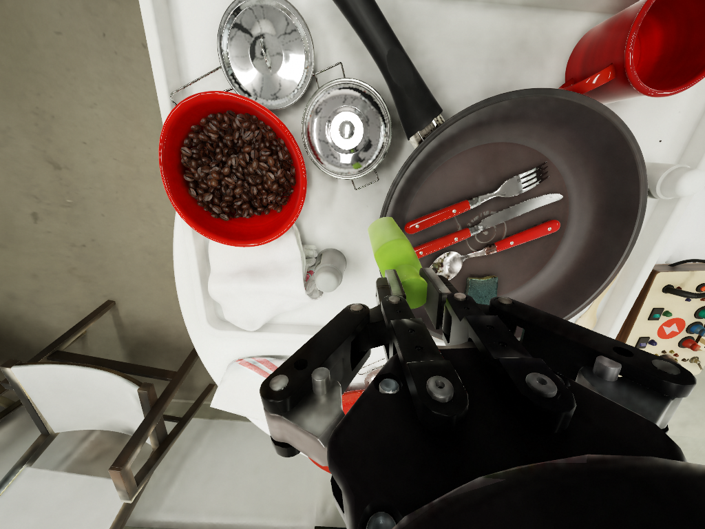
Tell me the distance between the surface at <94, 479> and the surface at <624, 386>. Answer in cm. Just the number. 161.8
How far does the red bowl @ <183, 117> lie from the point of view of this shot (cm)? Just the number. 26.8
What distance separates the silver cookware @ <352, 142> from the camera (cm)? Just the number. 27.4
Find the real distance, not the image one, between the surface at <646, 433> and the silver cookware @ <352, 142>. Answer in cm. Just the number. 28.2
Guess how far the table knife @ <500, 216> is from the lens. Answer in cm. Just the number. 34.5
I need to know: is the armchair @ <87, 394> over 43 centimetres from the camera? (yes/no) yes
